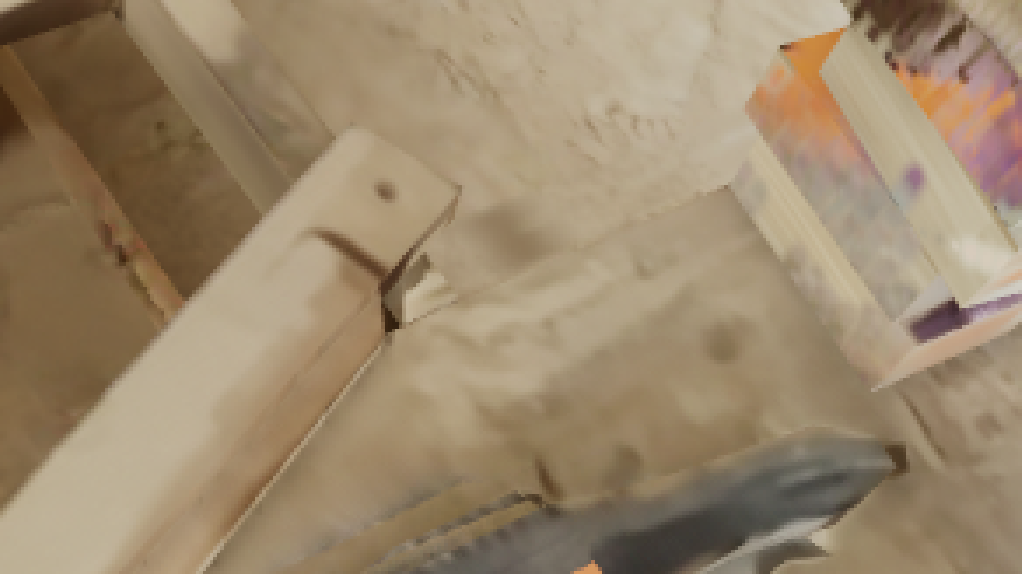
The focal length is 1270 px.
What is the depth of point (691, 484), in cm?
45.8
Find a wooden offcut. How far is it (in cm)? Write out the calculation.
Pixel: (225, 341)
Edge pixels: (129, 362), (234, 457)
Size in pixels = sqrt((234 - 129)^2 + (457 - 362)^2) = 142 px
True size ≈ 4.9 cm
Depth = focal length * true size / size in pixels = 1270 * 4.9 / 142 = 43.8 cm
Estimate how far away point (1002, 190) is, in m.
0.424
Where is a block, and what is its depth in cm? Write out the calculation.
Pixel: (803, 145)
Edge pixels: (785, 46), (896, 321)
Size in pixels = sqrt((896 - 785)^2 + (321 - 46)^2) = 297 px
True size ≈ 11.5 cm
Depth = focal length * true size / size in pixels = 1270 * 11.5 / 297 = 49.2 cm
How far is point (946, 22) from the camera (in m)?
0.420
